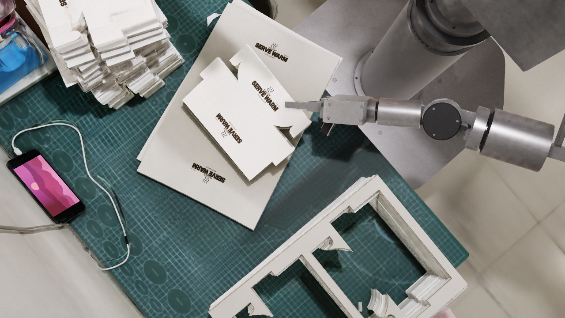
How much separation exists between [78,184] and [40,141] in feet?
0.402

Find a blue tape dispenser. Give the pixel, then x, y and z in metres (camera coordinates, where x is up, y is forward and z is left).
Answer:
(22, 51), at (0.214, 1.286, 0.520)

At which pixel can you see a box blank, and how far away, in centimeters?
(247, 128), 129.4 centimeters

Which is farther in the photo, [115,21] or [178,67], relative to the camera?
[178,67]

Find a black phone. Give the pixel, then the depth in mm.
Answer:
[38,171], 1321 mm

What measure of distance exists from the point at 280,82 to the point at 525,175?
1.189m

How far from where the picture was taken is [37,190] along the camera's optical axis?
4.254ft

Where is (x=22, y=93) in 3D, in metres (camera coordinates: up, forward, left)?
(0.138, 1.358, 0.549)

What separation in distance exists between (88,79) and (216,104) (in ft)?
0.847

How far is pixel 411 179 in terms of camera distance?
5.863 feet

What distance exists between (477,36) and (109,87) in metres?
0.707

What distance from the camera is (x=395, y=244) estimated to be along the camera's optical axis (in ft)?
4.492

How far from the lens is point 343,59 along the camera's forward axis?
1.814 meters

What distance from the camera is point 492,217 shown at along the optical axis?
2176mm

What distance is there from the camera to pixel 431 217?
137.9cm

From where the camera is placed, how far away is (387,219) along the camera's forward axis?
133.3 cm

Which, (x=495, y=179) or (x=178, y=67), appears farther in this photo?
(x=495, y=179)

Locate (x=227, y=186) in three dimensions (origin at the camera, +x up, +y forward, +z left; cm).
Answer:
(-5.8, 134.9, 11.6)

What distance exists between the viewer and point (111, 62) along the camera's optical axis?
1125 mm
